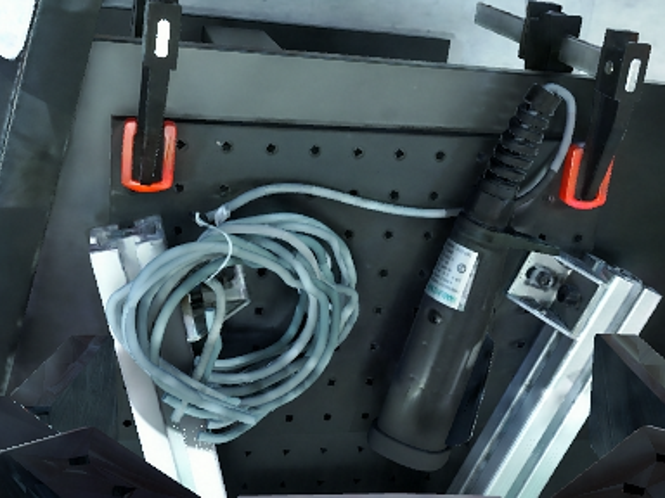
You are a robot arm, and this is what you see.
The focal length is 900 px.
Determine whether the corded black cylinder at (425, 393) or the surface at (12, 56) is closer to the camera.
The surface at (12, 56).
Determine whether the surface at (18, 239) or the surface at (432, 37) is closer to the camera.
The surface at (18, 239).
Determine whether the surface at (610, 194) or the surface at (175, 85) is closer to the camera.
The surface at (175, 85).
Estimate how far from the lens the surface at (589, 132) is. In cm, please.
About 54.0cm.
Please tell me the depth of the surface at (231, 421) as seen from the camera. In cm, please.
About 52.3cm.
Please compute the straight-line distance between the corded black cylinder at (425, 393) and the surface at (18, 239). In cm, please.
About 25.5cm.
